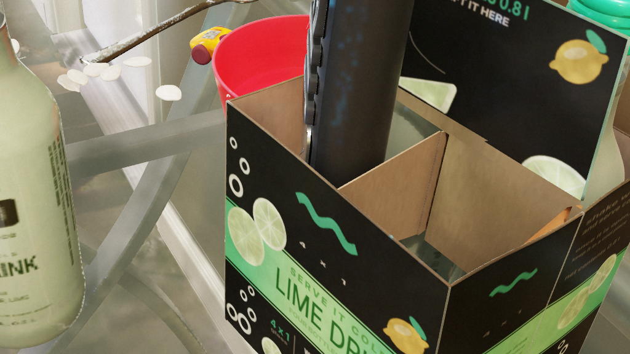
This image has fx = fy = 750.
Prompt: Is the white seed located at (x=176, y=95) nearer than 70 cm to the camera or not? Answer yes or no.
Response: Yes

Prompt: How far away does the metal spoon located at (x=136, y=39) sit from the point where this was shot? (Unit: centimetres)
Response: Roughly 50.3 cm

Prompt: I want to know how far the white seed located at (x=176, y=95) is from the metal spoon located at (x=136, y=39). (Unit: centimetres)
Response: Roughly 7.3 cm

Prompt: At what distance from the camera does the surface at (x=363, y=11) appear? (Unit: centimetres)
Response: Roughly 20.7 cm

